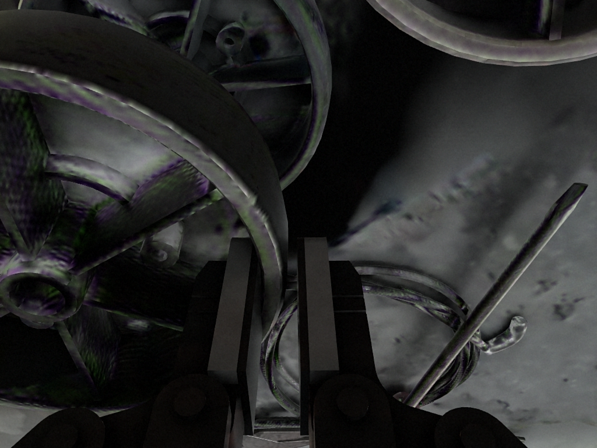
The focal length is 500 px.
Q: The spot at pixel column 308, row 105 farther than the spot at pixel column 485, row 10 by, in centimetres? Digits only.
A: 6.7
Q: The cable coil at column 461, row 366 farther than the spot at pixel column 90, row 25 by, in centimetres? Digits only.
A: 20.8
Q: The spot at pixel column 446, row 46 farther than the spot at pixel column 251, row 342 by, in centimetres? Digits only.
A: 2.1
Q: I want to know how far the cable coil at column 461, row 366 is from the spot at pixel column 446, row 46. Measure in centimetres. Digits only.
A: 23.3
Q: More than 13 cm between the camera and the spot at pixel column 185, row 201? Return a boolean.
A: false
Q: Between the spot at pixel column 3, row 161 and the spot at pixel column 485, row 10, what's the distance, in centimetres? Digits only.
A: 11.8
